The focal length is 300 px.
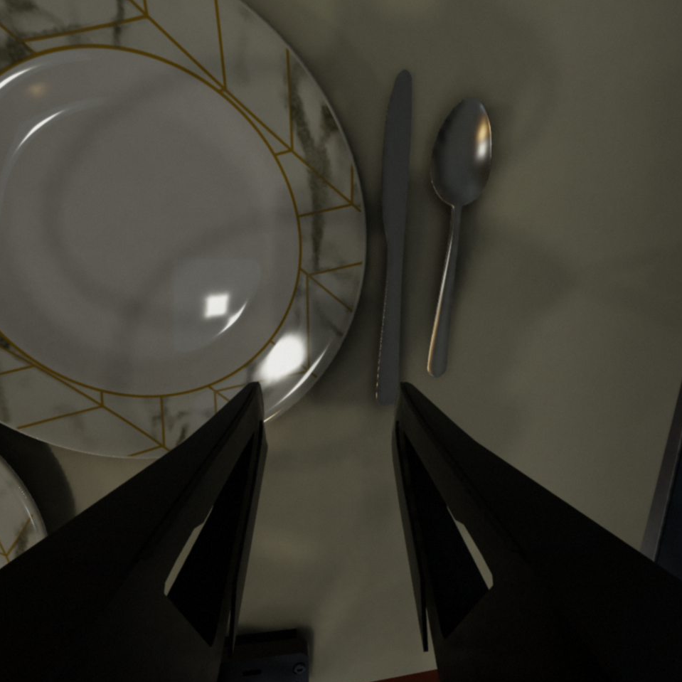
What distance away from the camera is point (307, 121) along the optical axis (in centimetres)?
15.5

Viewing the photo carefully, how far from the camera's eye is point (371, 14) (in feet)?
0.538

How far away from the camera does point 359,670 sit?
0.283 m

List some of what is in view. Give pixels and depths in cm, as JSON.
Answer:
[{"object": "silver spoon", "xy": [466, 157], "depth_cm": 18.6}, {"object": "silver knife", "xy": [395, 121], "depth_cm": 17.6}]

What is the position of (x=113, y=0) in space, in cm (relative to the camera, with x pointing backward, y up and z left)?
(-13.4, 15.5, 10.4)

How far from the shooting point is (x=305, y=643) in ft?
0.824

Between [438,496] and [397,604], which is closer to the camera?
[438,496]

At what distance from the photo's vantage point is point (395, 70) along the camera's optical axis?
0.172m

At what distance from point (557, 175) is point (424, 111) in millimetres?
99

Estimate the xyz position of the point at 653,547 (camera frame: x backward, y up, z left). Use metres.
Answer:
(-0.362, -0.242, -0.365)

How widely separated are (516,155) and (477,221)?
4.6 centimetres

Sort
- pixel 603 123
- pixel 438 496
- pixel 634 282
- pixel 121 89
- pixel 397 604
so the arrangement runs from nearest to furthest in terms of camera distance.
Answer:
pixel 438 496 → pixel 121 89 → pixel 603 123 → pixel 634 282 → pixel 397 604

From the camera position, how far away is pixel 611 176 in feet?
0.671

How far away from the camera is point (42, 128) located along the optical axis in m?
0.150

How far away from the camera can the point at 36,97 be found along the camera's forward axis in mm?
144

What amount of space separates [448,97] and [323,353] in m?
0.170

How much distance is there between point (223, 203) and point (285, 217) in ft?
0.119

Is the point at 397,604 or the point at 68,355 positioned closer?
the point at 68,355
